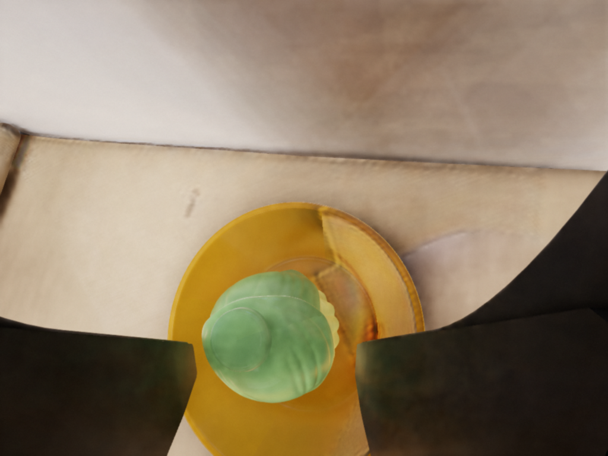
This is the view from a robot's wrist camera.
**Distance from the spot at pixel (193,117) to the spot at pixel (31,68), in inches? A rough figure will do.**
2 in

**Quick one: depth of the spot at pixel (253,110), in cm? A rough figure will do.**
12 cm

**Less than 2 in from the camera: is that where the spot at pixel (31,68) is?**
no

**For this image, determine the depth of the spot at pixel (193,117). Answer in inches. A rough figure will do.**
5 in

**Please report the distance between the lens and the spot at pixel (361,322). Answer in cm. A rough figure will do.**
13 cm

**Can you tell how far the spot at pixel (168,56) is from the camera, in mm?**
92 mm

